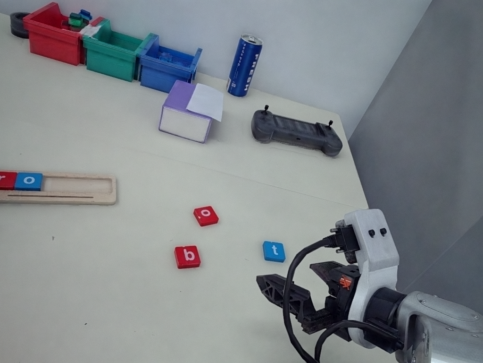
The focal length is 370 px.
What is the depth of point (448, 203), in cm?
63.4
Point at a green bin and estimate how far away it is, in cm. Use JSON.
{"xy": [108, 54], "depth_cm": 80.9}
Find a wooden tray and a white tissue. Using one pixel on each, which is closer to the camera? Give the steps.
Wooden tray: pixel (63, 190), depth ≈ 55.7 cm
White tissue: pixel (205, 96), depth ≈ 77.8 cm
Compare the depths: 55.7 < 77.8
Closer: wooden tray
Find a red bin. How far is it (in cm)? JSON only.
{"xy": [37, 26], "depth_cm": 78.1}
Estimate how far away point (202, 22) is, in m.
0.927
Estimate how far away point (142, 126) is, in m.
0.740
